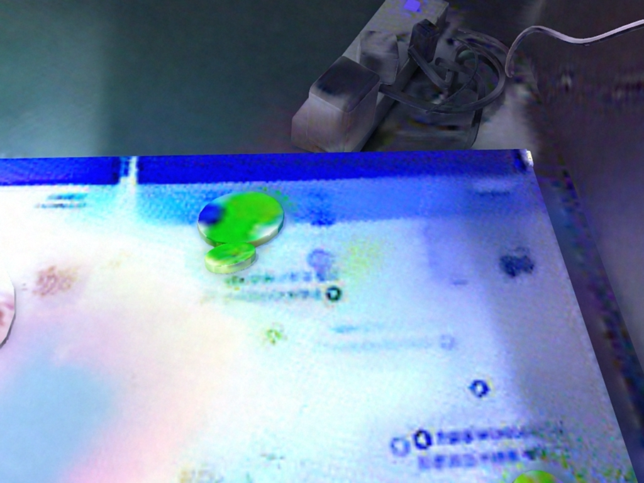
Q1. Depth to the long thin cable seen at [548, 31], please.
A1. ~47.0 cm

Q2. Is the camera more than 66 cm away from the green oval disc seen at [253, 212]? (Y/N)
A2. N

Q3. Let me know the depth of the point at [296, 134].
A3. ~66.9 cm

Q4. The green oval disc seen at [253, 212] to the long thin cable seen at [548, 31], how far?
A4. ~22.5 cm

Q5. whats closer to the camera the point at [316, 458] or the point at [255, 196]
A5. The point at [316, 458]

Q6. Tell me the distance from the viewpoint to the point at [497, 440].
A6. ~38.4 cm

